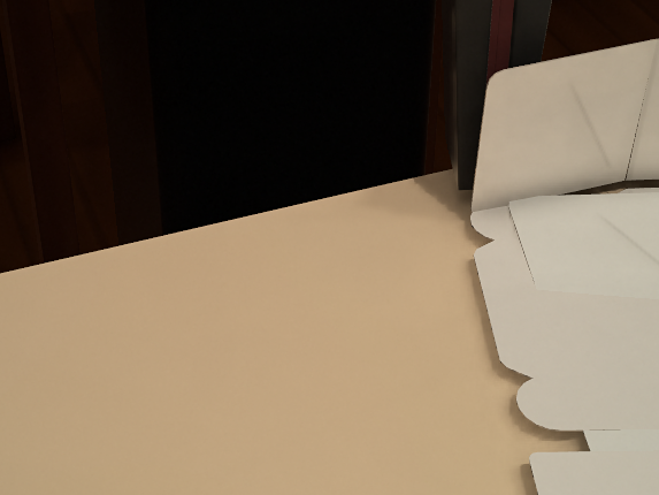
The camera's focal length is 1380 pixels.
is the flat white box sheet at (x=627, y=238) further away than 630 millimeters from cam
No.

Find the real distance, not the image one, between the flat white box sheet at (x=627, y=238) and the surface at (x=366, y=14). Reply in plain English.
Roughly 410 millimeters in a straight line.

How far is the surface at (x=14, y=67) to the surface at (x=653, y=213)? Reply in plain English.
~915 millimeters

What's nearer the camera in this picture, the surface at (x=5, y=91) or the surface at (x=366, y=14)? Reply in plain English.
I'd say the surface at (x=366, y=14).

